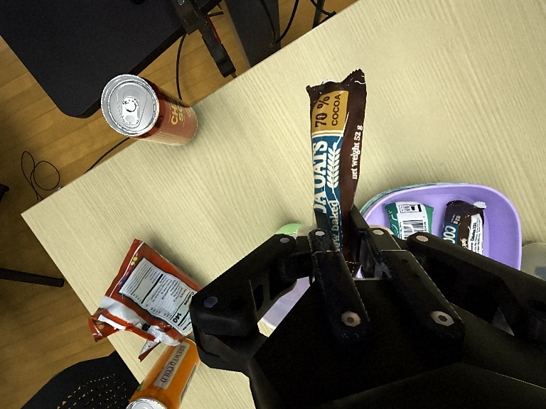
Question: Compare the depth of the snack bar near 338,160 and the dark red soda can near 143,108. Which is farther? Tell me briefly.
Answer: The dark red soda can is further away.

Question: Work out how far the red candy bag near 138,284 is from the camera's viewpoint. Round it. Tell me briefly.
Answer: I'd estimate 31 cm.

Question: Do you think the surface at 28,104 or the surface at 472,68 is closer to the camera? Tell me briefly.
Answer: Pretty sure it's the surface at 472,68.

Question: farther from camera: the surface at 266,231 than the surface at 483,263? Answer yes or no.
Answer: yes

Question: Guess how far the surface at 524,176 is from the lens. Round it. Tell me briefly.
Answer: Somewhere near 32 cm.

Question: How far is the snack bar near 338,160 to the surface at 181,112? Round it. Tell me briefly.
Answer: 20 cm

Question: How far into the scene is the surface at 181,112, counting from the camera? Round it. Tell me briefly.
Answer: That's 27 cm.

Question: Quick one: depth of the surface at 359,33? Round it. Tell me briefly.
Answer: Its depth is about 30 cm.

